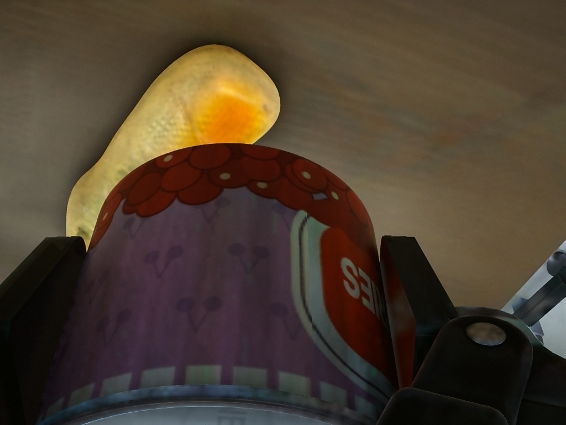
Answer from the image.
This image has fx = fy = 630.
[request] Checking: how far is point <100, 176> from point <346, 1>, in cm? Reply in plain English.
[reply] Taking depth into account, point <100, 176> and point <346, 1> are 9.3 cm apart.
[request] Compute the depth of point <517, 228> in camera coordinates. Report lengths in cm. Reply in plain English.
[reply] Seen from the camera, point <517, 228> lies at a depth of 23.6 cm.
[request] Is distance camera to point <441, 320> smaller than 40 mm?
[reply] No.
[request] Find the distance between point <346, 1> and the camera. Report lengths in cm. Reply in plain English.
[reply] Point <346, 1> is at a depth of 17.7 cm.
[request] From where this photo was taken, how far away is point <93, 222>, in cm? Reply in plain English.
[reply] Point <93, 222> is at a depth of 20.7 cm.
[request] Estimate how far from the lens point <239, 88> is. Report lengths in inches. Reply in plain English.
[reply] The z-distance from the camera to point <239, 88> is 6.9 in.
